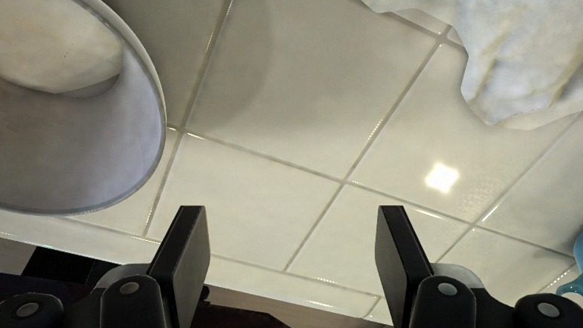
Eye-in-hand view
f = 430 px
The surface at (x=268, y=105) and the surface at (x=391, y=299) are 16 cm apart.
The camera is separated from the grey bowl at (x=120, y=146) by 23 cm.
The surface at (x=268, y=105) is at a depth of 25 cm.
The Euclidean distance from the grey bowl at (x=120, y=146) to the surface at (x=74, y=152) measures 3 cm.
